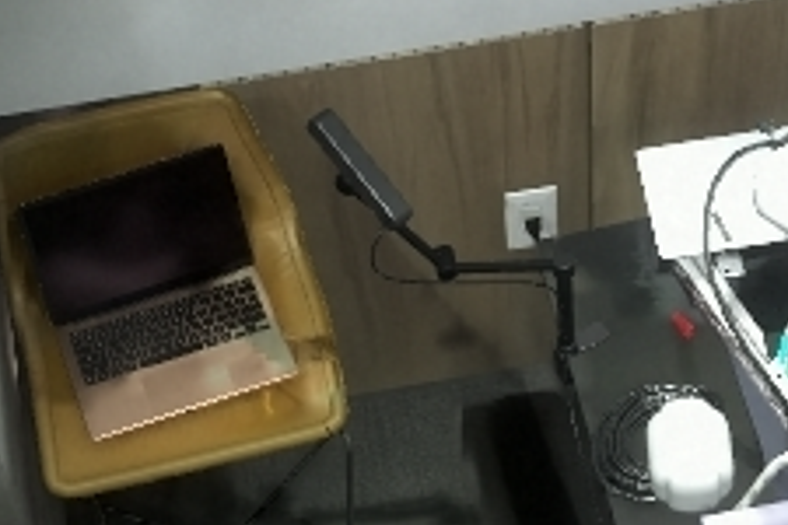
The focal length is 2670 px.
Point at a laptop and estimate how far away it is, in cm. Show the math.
Position in the image: (162, 348)
Opposite edges: (117, 175), (195, 409)
Span in pixels = sqrt((195 - 117)^2 + (409 - 175)^2) = 247 px
Actual span ≈ 35.3 cm
Distance from the camera = focal length * actual span / span in pixels = 2670 * 35.3 / 247 = 381.6 cm
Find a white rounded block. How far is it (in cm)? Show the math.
Position in the image: (695, 470)
Opposite edges: (689, 399), (689, 510)
Span in pixels = 510 - 399 = 111 px
Actual span ≈ 15.2 cm
Distance from the camera = focal length * actual span / span in pixels = 2670 * 15.2 / 111 = 365.6 cm
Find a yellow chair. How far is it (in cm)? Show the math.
Position in the image: (47, 145)
Opposite edges: (38, 436), (342, 375)
Span in pixels = sqrt((342 - 38)^2 + (436 - 375)^2) = 310 px
Actual span ≈ 43.5 cm
Distance from the camera = focal length * actual span / span in pixels = 2670 * 43.5 / 310 = 374.7 cm
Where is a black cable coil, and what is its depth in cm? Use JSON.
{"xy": [642, 397], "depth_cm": 358.8}
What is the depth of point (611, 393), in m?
3.602
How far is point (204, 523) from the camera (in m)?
4.543
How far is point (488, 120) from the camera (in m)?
4.104
